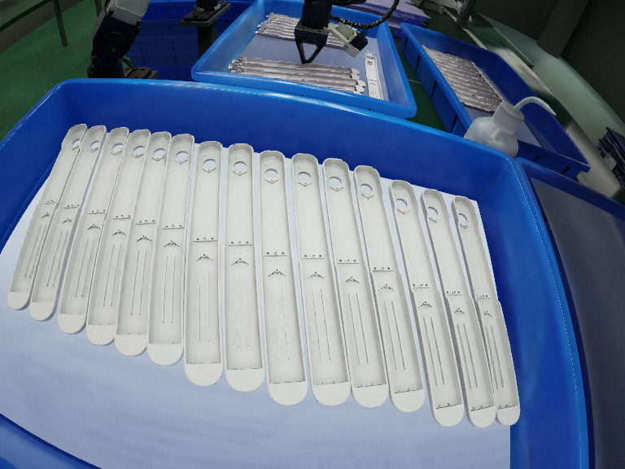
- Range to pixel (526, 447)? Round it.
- 19cm
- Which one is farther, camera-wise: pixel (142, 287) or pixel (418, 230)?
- Pixel (418, 230)
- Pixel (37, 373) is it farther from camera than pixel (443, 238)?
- No
